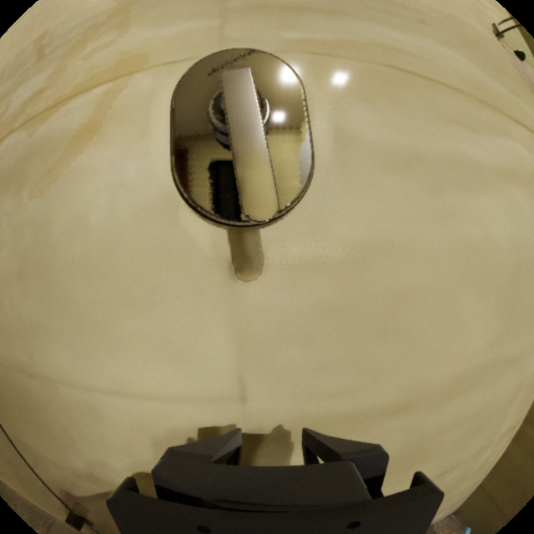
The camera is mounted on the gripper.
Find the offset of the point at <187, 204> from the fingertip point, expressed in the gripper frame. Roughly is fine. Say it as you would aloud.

Left six centimetres, up sixteen centimetres and forward one centimetre.

